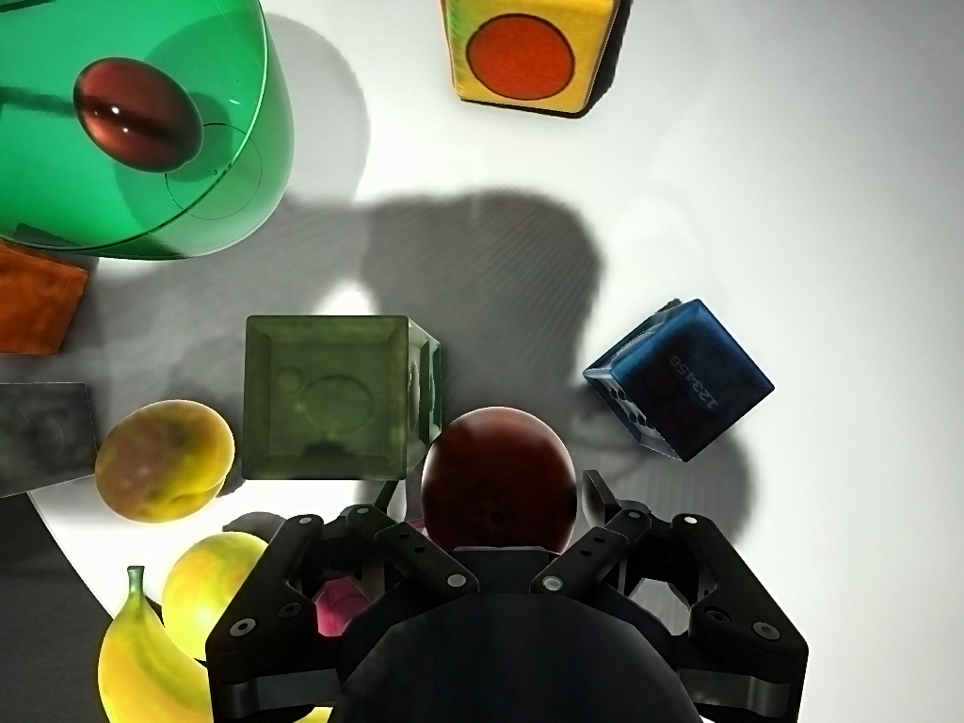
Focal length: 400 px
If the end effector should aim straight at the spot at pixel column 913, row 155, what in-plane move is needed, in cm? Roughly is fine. Right by 25cm, up by 18cm
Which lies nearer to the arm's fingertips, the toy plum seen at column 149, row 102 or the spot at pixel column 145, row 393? The spot at pixel column 145, row 393
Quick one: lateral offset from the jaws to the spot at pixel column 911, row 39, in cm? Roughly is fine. Right by 25cm
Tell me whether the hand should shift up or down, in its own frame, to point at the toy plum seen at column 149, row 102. Up
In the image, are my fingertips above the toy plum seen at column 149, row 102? No
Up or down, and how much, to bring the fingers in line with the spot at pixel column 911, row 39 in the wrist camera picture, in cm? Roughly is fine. Up by 25cm
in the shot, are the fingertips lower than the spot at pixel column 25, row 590 No
